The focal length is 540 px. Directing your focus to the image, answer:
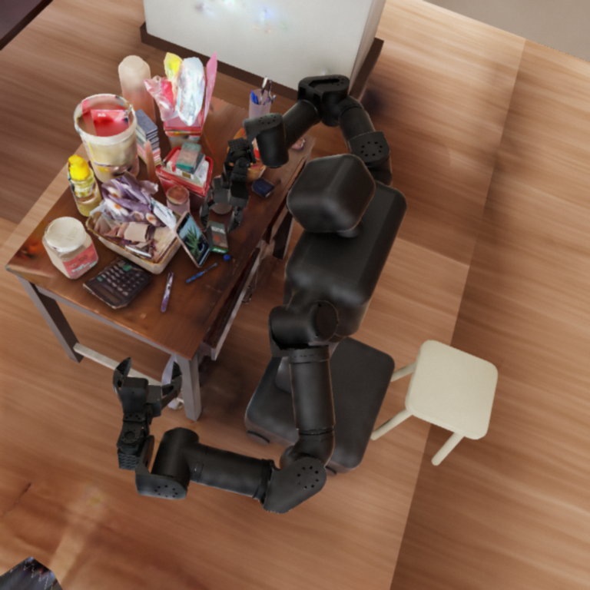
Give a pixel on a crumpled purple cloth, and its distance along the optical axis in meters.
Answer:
[125,194], 1.550 meters

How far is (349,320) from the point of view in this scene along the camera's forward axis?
1.20m

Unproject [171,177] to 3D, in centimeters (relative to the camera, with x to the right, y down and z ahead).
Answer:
(-36.7, -35.1, 161.5)

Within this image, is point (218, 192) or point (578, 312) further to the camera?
point (578, 312)

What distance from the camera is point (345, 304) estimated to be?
1.14 m

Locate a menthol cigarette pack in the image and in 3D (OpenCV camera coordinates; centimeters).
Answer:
(220, 240), at (-22.4, -16.2, 162.1)

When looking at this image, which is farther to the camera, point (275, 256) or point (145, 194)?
point (275, 256)

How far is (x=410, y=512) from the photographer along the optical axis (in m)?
2.10

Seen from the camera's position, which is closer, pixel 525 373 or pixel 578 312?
pixel 525 373

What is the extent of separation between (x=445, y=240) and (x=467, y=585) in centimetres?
153.0

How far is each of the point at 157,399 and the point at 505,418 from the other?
172.1 centimetres

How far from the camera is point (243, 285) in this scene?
5.366ft

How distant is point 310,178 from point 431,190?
1911 mm

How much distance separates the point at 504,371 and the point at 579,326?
49.6 cm

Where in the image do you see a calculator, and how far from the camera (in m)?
(115, 278), 1.532 m

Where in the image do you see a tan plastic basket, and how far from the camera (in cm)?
[164, 260], 148.3 cm

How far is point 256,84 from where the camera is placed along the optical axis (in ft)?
9.87

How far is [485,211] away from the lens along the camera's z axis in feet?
9.34

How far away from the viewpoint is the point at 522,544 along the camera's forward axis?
6.913ft

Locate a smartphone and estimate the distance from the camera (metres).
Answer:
[187, 227], 1.522 metres

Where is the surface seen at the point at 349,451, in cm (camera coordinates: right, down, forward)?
(19.2, 55.5, 192.5)

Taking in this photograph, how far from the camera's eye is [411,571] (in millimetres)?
2008
